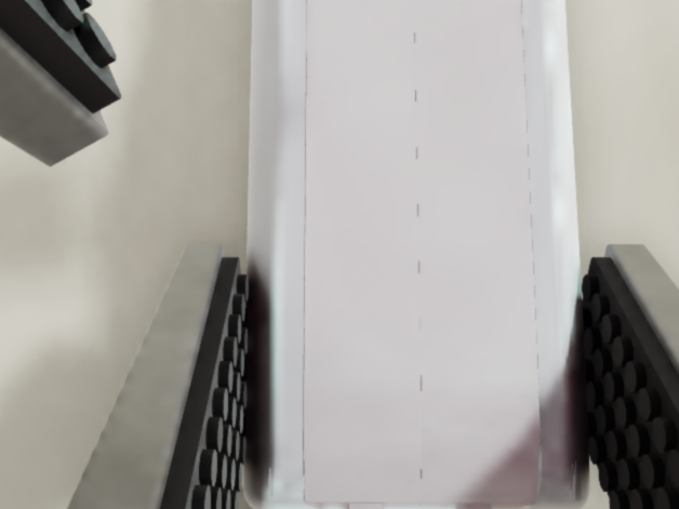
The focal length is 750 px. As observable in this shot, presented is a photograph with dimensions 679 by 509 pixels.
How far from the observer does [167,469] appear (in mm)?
60

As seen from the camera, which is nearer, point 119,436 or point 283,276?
point 119,436

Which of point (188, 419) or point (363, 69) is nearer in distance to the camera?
point (188, 419)

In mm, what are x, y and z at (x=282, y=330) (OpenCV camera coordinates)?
(-6, 8, 83)

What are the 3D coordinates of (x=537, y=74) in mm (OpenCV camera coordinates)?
(23, -21, 88)

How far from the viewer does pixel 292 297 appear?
8.3 cm

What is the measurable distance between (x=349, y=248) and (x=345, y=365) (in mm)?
13

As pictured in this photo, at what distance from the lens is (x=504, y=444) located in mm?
81

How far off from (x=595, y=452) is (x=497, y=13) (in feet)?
0.170

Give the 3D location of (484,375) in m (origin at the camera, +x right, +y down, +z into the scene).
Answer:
(0.016, 0.013, 0.081)

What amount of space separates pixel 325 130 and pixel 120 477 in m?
0.045

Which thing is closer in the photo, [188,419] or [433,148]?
[188,419]

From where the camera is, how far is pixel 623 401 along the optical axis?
3.02 inches

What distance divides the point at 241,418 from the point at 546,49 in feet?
0.181

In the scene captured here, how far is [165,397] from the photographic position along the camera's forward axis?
6.7 centimetres

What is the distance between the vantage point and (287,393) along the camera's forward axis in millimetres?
82

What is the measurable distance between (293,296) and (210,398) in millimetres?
18

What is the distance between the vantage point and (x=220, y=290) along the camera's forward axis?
0.271 feet

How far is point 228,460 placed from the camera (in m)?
0.076

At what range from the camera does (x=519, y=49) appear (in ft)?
0.288

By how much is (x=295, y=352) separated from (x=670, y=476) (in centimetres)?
3.9
